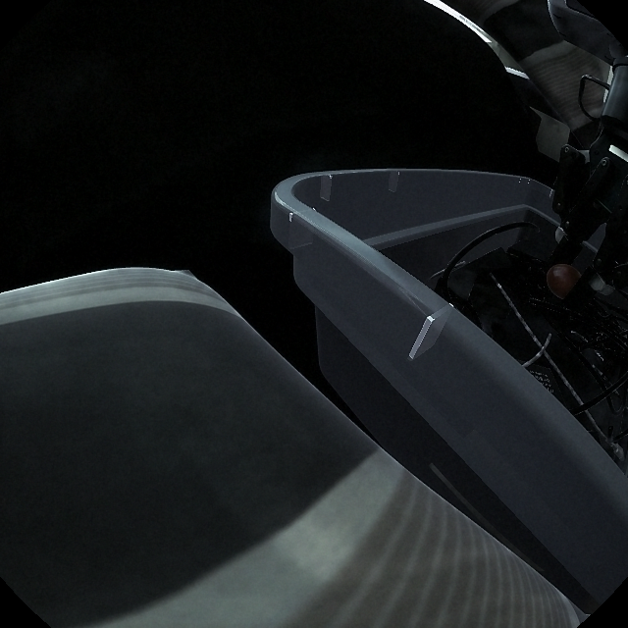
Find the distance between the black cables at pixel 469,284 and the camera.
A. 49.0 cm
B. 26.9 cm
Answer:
B.
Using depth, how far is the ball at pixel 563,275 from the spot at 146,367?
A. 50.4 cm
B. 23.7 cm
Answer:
B.
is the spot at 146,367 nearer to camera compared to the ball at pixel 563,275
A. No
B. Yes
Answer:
B.
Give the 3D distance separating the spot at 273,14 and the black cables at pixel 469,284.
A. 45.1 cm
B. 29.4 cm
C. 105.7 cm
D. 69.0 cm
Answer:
B.
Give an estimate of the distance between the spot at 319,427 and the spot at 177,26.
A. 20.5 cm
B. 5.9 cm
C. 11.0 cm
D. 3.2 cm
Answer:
A.
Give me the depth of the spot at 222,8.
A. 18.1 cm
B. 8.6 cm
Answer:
B.
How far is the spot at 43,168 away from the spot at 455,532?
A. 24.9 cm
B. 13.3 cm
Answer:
A.
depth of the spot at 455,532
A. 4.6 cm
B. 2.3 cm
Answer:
A.
